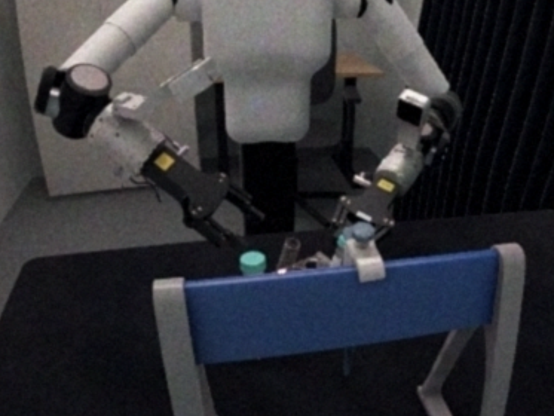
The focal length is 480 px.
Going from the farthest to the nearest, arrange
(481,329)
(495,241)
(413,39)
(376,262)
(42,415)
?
(413,39) → (495,241) → (481,329) → (42,415) → (376,262)

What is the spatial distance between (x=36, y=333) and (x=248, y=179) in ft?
1.922

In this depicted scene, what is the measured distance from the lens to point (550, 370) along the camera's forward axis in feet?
1.891

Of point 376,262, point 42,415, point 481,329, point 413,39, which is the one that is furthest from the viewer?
point 413,39

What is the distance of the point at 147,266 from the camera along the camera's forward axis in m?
0.837

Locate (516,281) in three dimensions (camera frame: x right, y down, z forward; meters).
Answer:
(0.202, 0.060, 0.368)

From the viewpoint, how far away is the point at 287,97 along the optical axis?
3.229 feet

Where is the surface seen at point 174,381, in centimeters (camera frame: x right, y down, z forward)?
(-8.0, 13.0, 34.6)

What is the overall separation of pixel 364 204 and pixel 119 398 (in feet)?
1.430

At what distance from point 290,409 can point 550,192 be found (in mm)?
1001

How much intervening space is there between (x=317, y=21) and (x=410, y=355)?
2.107 ft

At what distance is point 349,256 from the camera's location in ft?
1.222

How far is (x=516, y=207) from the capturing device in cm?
137.6

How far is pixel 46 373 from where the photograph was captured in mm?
604

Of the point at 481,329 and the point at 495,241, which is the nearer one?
the point at 481,329

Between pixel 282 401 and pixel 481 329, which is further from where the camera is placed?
pixel 481 329

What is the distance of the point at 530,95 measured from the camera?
131.1cm

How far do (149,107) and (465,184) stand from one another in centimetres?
143.1

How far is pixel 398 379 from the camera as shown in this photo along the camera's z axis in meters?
0.589

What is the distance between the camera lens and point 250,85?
0.968 metres

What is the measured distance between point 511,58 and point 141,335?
1333 millimetres

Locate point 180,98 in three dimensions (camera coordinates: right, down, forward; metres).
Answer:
(-0.097, -0.109, 0.467)
